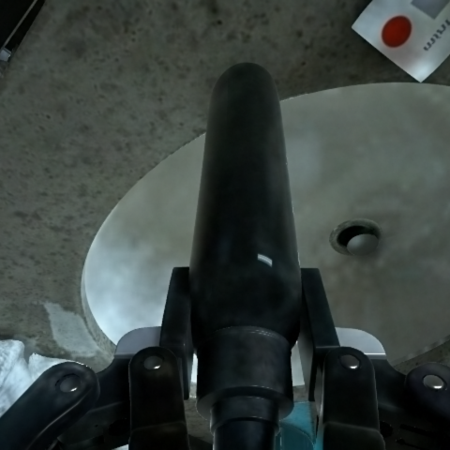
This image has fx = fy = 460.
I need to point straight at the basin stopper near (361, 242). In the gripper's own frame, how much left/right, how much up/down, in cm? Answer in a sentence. Aligning the claw with the basin stopper near (361, 242) in the gripper's own frame takes 15.0 cm right and 19.2 cm down.
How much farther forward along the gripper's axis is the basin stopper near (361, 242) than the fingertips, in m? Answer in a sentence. To be level with the basin stopper near (361, 242), the gripper must still advance 0.334 m.
